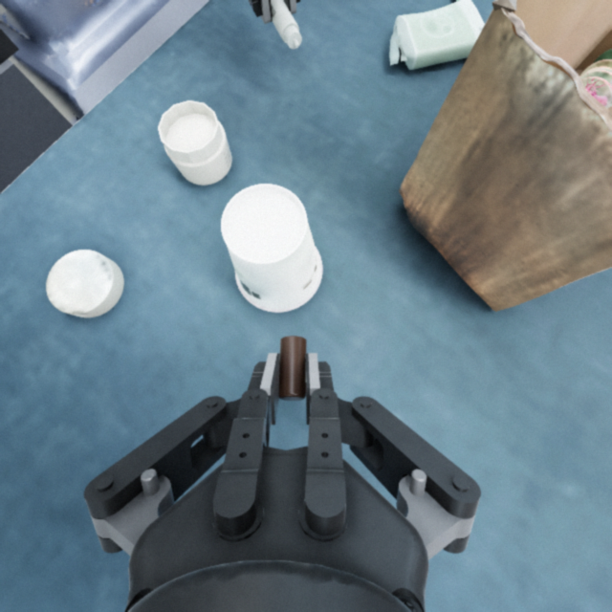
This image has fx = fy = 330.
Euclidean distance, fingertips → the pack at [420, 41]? 320 mm.
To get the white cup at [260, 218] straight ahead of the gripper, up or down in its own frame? Up.
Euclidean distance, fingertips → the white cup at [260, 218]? 95 mm.
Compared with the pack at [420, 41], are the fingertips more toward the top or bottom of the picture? Bottom.
